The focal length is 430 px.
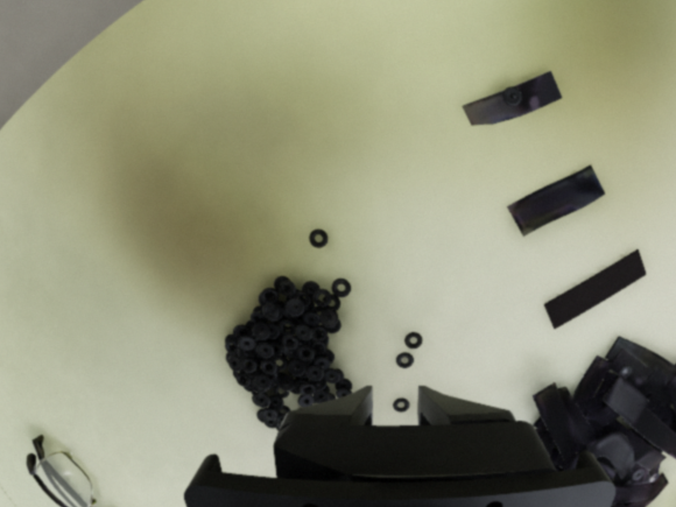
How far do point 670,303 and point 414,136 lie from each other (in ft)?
0.535

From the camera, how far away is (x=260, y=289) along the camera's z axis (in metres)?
0.202

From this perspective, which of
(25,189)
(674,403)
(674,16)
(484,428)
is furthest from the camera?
(25,189)

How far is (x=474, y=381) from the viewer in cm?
19.8

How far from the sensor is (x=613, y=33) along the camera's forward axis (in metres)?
0.156

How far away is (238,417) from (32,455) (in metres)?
0.184

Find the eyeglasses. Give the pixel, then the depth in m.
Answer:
(65, 474), 0.236 m

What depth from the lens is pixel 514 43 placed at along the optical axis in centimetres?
16.5

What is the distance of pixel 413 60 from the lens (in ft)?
0.567

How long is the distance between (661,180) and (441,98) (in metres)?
0.119

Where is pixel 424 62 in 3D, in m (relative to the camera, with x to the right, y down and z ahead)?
(0.036, -0.085, 0.172)

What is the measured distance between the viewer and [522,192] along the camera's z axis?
0.584 feet

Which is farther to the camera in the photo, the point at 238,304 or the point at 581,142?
the point at 238,304

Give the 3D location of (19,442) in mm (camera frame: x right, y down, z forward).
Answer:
(-264, 146, 256)

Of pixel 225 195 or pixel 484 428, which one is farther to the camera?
pixel 225 195

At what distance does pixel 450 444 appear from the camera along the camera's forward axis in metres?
0.097

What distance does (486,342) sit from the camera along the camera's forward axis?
0.193 m

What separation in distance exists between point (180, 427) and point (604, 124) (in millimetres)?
278
